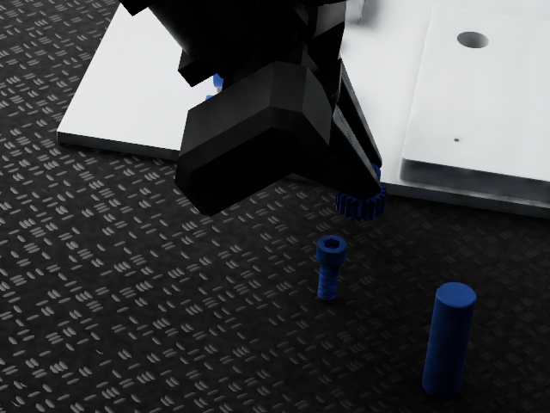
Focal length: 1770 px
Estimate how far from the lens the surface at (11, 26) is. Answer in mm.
roughly 945 millimeters
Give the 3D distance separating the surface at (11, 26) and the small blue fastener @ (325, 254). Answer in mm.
roughly 275 millimeters
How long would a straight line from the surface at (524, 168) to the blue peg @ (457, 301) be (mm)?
roughly 149 millimeters
